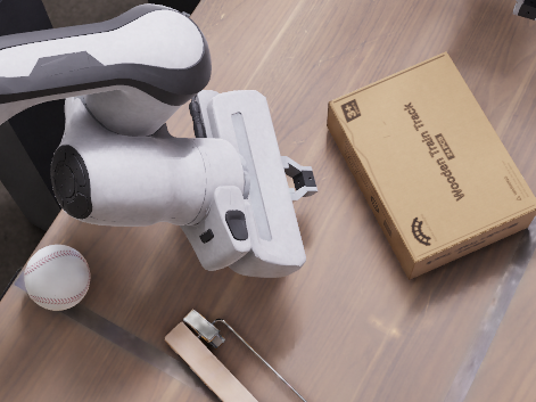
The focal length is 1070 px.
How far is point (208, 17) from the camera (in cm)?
133.3
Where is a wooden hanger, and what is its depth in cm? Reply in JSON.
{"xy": [209, 363], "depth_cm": 114.7}
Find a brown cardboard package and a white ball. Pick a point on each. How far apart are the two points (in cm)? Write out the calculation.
Brown cardboard package: at (454, 195), depth: about 113.9 cm
White ball: at (48, 271), depth: about 114.6 cm
Difference across the image: about 44.0 cm
Depth difference = 114.6 - 113.9 = 0.7 cm
Straight-line distance = sqrt(difference across the image^2 + depth difference^2) = sqrt(44.0^2 + 0.7^2) = 44.0 cm
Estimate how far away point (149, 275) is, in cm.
120.9
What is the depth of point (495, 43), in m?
1.279
